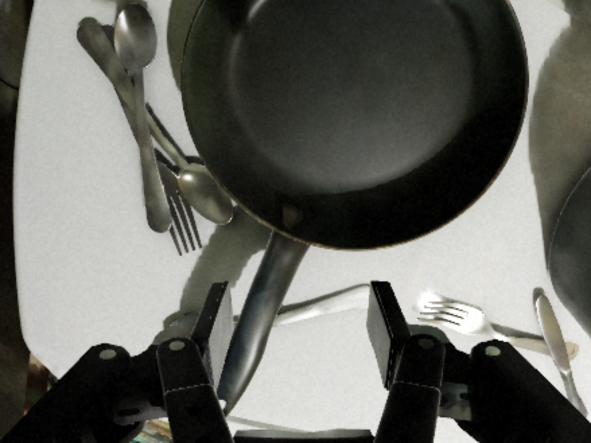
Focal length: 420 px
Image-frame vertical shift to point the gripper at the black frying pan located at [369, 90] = up
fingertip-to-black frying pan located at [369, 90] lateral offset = right 4.6cm
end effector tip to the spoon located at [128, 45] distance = 20.4cm
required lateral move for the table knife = right
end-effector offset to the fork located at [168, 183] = left 8.8cm, up 1.1cm, forward 13.4cm
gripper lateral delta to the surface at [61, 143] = left 17.4cm
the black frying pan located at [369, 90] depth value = 25.4cm
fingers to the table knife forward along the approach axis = 12.9cm
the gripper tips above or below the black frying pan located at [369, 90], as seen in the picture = below
